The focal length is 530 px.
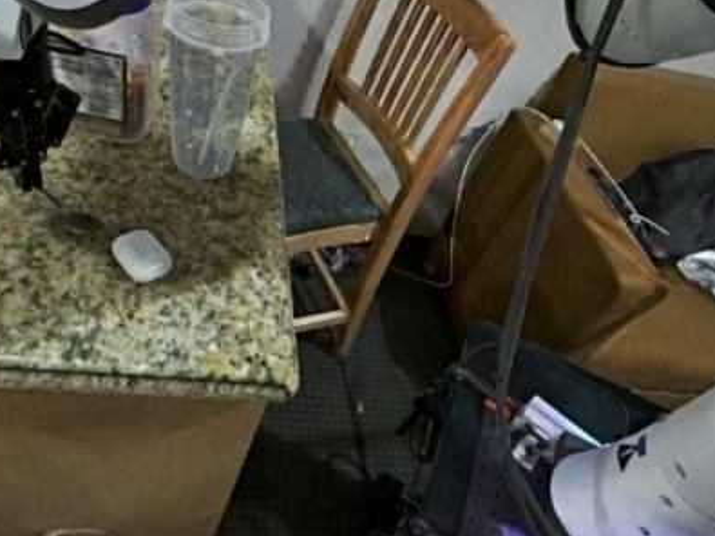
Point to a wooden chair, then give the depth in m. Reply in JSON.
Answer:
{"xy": [348, 201], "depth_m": 1.236}

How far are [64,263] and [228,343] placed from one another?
181mm

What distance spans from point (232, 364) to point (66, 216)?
23.4cm

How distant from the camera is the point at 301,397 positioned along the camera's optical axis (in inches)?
61.54

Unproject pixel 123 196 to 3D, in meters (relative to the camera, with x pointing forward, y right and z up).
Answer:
(0.556, -0.266, 0.080)

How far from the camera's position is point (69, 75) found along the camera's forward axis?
544 mm

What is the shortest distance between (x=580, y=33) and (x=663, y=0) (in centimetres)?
10.5

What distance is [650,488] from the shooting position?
1.858 ft

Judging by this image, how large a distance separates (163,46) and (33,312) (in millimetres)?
539

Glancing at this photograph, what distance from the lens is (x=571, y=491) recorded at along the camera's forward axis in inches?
25.37

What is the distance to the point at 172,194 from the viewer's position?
583 mm

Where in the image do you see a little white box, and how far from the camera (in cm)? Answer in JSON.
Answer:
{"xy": [138, 258], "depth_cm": 47.8}

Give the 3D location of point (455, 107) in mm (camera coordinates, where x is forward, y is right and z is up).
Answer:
(1092, 172, 308)

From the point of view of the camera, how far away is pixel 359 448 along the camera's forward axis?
4.976 ft

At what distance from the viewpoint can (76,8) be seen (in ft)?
0.937

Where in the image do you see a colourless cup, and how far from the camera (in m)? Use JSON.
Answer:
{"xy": [214, 111], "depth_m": 0.543}

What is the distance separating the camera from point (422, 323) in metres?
1.938
